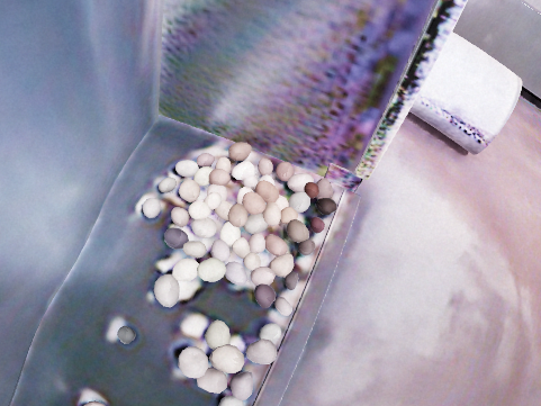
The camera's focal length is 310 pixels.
Input: how far between the pale grey pebble at (163, 291) and the spot at (537, 6)
Output: 12.9 inches.
Input: Do you think the spot at (243, 167) or the pale grey pebble at (163, 291) is closer to the camera?
Output: The pale grey pebble at (163, 291).
Input: how far between the spot at (313, 183) and the spot at (292, 236)
Output: 1.0 inches.
Input: How far off is the spot at (534, 91) from whoever took this picture?
Output: 7.8 inches.
Input: what is distance between the spot at (264, 278) and the spot at (458, 48)
Output: 6.2 inches.
Input: distance from camera to the spot at (537, 6)?
Output: 5.7 inches.
Input: Find the depth of the spot at (313, 183).
Output: 5.3 inches.
Input: the camera and the spot at (264, 278) more than 10 inches apart? Reply YES or NO.
Output: NO.
